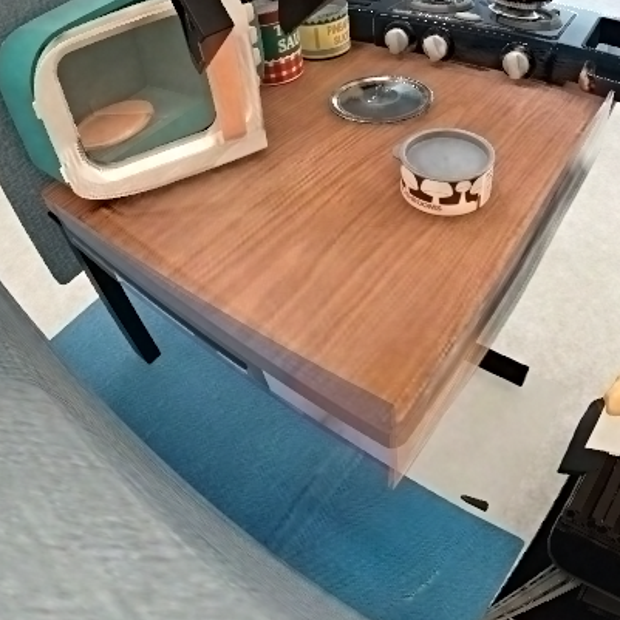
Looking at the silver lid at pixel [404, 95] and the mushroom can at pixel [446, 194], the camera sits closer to the mushroom can.
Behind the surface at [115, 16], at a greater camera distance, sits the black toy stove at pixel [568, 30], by 0.150 m.
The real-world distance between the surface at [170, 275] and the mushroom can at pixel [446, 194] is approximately 0.190 m.
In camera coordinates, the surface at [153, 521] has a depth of 0.165 m.
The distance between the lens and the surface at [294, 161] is 0.398 m.
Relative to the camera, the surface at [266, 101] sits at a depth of 0.476 m.
